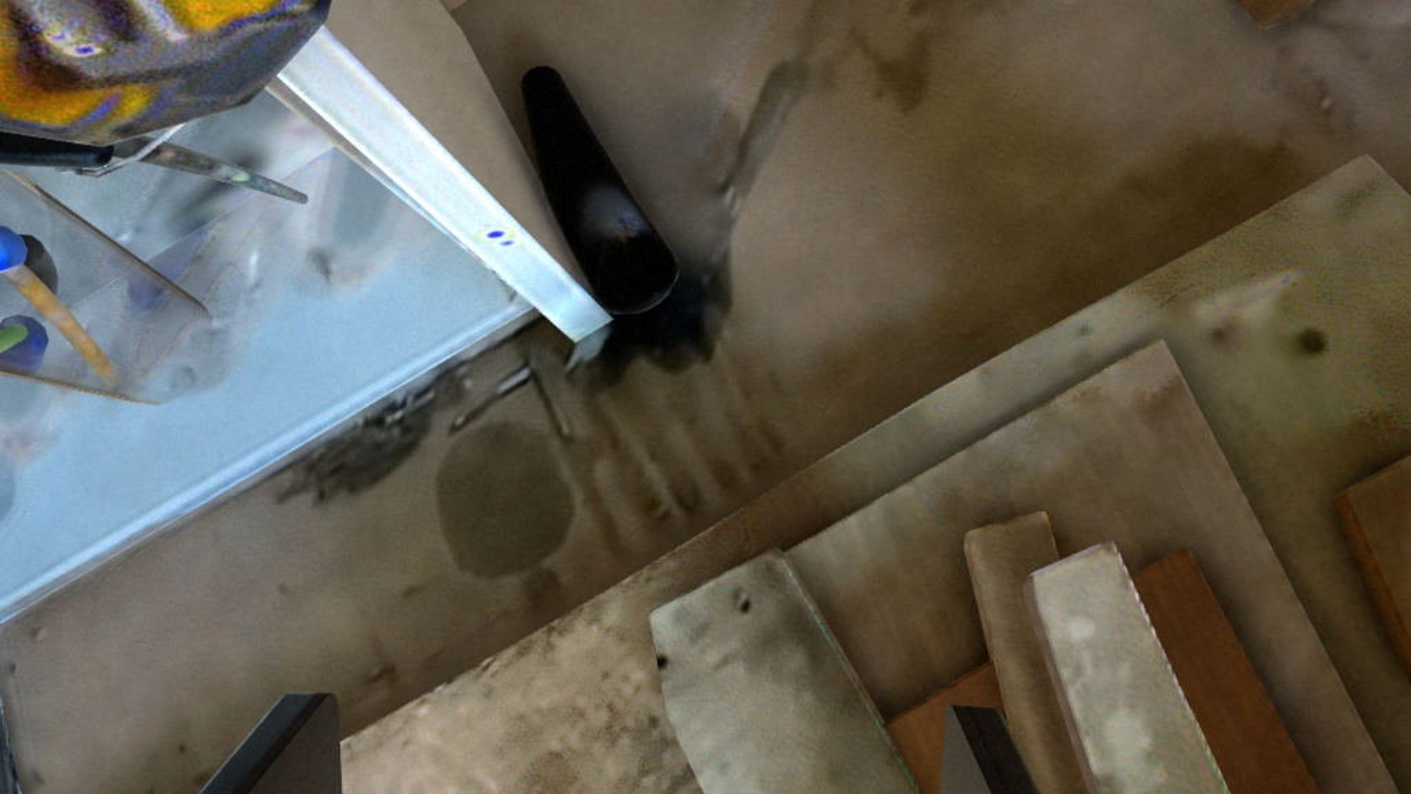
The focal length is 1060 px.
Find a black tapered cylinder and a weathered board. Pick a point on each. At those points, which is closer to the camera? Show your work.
Black tapered cylinder: pixel (567, 171), depth ≈ 39.5 cm
Weathered board: pixel (746, 691), depth ≈ 29.2 cm
Comparison: 29.2 < 39.5
Answer: weathered board
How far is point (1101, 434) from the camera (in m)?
0.309
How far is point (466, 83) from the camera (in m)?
0.384
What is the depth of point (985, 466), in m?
0.315
